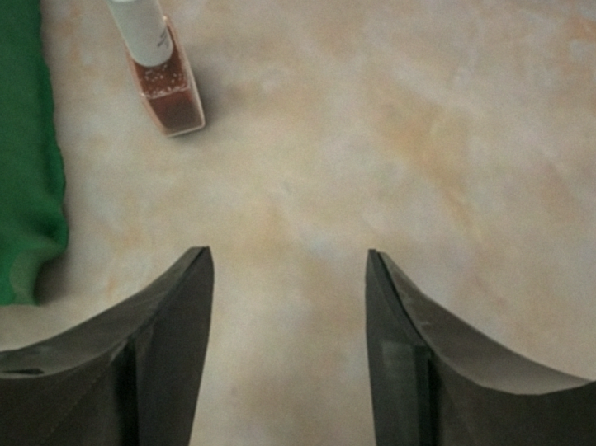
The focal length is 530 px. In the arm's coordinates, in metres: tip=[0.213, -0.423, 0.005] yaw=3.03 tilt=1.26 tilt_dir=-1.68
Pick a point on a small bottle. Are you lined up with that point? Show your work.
Small bottle: at (182, 102)
Where the gripper would land if it went straight down: (295, 293)
Error right in the image ≈ -0.044 m
Error up in the image ≈ 0.068 m
Image right, in the arm's axes = (cos(yaw), sin(yaw)) = (cos(3.03), sin(3.03)) = (-0.994, 0.111)
Image up, in the arm's axes = (-sin(yaw), cos(yaw)) = (-0.111, -0.994)
Move = error right * image right + error up * image up = -0.044 * (-0.994, 0.111) + 0.068 * (-0.111, -0.994) = (0.036, -0.072) m
Target = tip + move = (0.213, -0.423) + (0.036, -0.072) = (0.249, -0.495) m
Distance to move = sqrt(0.036^2 + (-0.072)^2) = 0.080 m
Lined up (within 0.02 m)? 0.080 >= 0.02, so no
